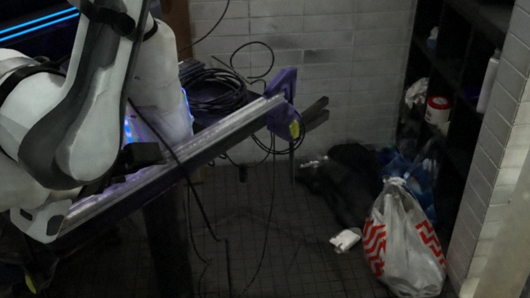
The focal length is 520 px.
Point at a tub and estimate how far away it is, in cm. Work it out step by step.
Location: (439, 113)
Edges: (434, 124), (441, 96)
Apparent size = √((441 - 434)² + (124 - 96)²) = 29 px
Real size ≈ 12.3 cm
Distance = focal length · real size / apparent size = 520 · 12.3 / 29 = 220.6 cm
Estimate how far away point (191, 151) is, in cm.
99.9
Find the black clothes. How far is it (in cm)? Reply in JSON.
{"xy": [355, 210], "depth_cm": 219.5}
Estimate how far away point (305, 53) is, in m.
2.284
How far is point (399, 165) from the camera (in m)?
2.158
